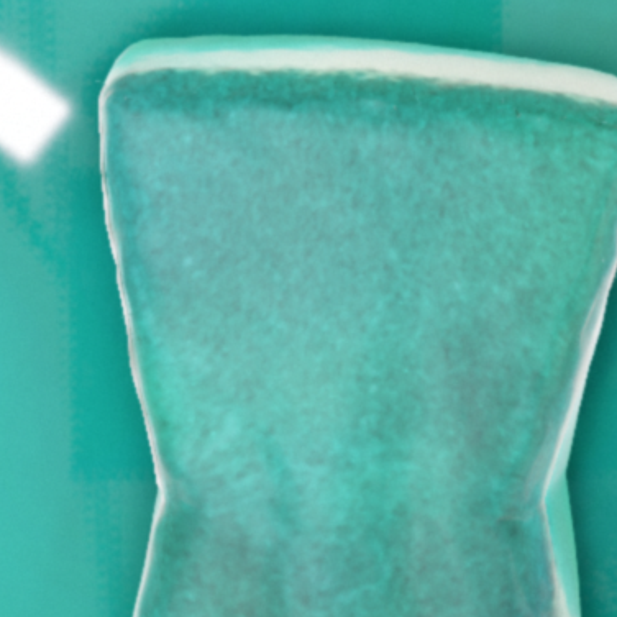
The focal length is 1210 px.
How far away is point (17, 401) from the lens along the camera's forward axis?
0.139m

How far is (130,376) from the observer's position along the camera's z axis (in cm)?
13.8

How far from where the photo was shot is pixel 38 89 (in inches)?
5.19

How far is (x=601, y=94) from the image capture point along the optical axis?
0.396 ft

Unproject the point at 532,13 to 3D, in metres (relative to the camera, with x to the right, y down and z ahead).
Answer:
(0.024, -0.032, 0.129)

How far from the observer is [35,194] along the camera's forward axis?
5.28 inches

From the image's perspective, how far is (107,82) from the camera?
0.401 ft

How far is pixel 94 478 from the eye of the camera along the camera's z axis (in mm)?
140

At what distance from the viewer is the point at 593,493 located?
0.456 ft

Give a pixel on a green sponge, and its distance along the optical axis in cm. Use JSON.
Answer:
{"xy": [411, 545], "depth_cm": 12.5}
